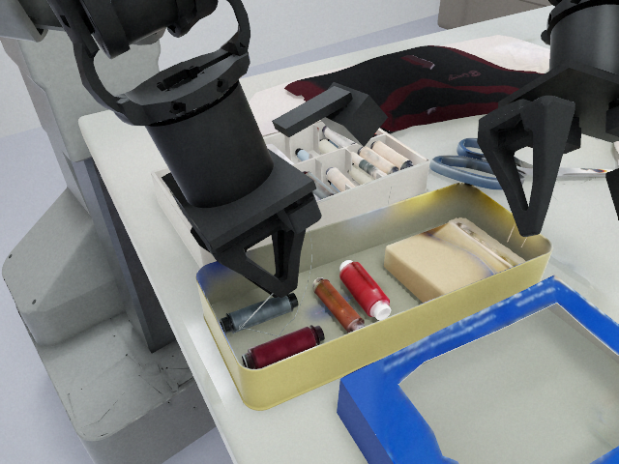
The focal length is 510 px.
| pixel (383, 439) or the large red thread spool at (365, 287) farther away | the large red thread spool at (365, 287) |
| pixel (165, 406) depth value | 1001 mm |
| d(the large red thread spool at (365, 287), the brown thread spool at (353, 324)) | 33 mm |
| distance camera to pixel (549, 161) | 294 mm |
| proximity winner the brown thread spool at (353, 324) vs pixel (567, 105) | pixel (567, 105) |
